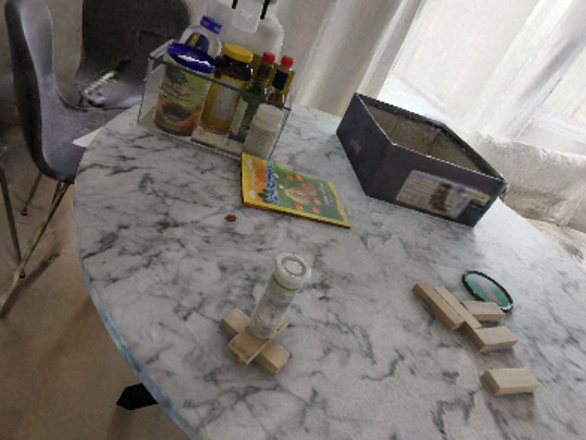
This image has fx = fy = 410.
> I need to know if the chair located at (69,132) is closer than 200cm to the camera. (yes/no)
Yes.
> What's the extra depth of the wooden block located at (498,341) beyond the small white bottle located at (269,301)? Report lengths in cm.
Approx. 20.2cm.
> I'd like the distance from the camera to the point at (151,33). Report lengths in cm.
Approx. 163.0cm.
